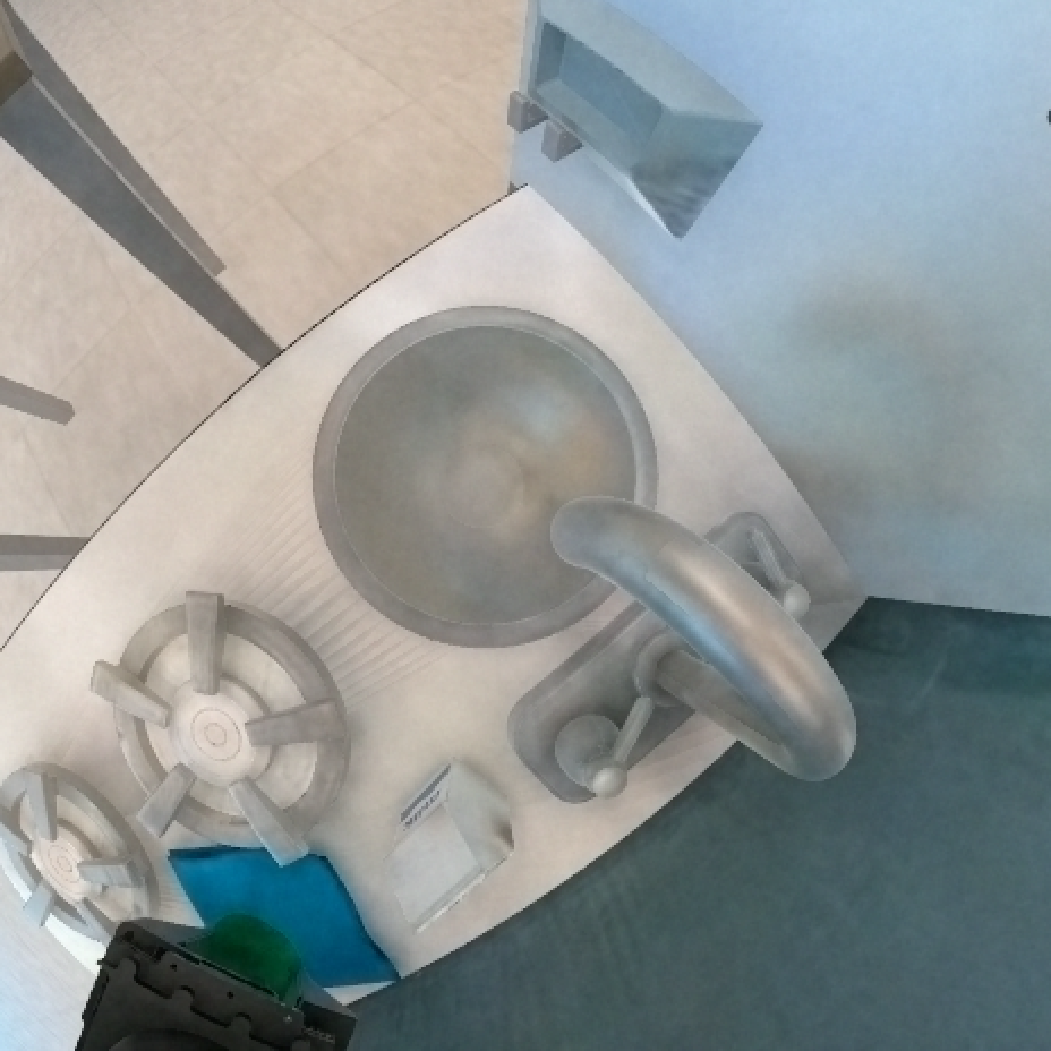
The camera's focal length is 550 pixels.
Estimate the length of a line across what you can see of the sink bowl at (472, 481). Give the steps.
Actual span ≈ 16.2 cm
Edges: (410, 631), (553, 319)
Apparent span = √((553 - 410)² + (631 - 319)²) = 343 px
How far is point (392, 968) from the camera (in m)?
0.227
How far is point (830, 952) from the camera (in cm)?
11.5
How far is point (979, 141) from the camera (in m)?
0.070
